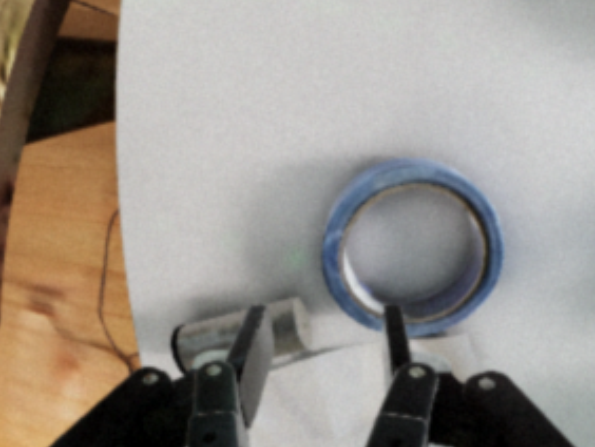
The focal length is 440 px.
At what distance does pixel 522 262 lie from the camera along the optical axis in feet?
0.770

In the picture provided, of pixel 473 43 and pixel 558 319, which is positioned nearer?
pixel 473 43

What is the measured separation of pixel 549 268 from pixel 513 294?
1.09 inches

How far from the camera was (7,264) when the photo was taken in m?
1.159

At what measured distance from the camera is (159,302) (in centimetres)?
27.8

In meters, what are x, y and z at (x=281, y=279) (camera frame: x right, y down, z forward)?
(-0.010, 0.033, 0.259)

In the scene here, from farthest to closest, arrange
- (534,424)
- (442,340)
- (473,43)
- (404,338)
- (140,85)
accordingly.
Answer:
1. (442,340)
2. (140,85)
3. (473,43)
4. (404,338)
5. (534,424)

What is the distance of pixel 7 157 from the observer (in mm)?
308

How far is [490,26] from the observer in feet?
0.641

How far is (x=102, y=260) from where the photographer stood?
110.4 cm

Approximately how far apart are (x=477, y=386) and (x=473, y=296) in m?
0.129

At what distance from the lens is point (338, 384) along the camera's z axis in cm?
27.7

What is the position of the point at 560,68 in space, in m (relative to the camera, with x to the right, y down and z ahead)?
(0.138, -0.087, 0.195)

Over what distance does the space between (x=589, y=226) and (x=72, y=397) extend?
156.4 centimetres

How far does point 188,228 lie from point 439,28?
18.0 cm

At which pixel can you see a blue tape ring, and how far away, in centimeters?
(452, 302), 22.6 centimeters

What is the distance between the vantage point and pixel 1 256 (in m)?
0.356

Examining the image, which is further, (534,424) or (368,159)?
(368,159)
